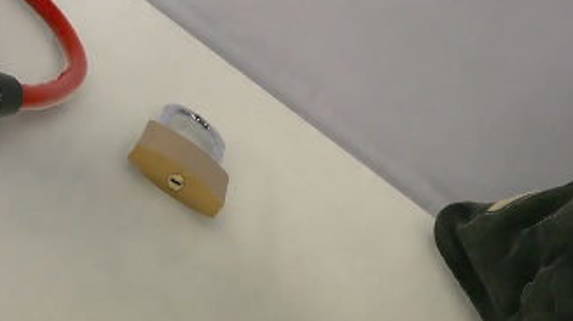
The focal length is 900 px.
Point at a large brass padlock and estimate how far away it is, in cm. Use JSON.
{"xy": [163, 157], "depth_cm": 47.4}
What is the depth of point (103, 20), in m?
0.661
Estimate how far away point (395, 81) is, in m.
0.811
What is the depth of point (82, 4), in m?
0.658
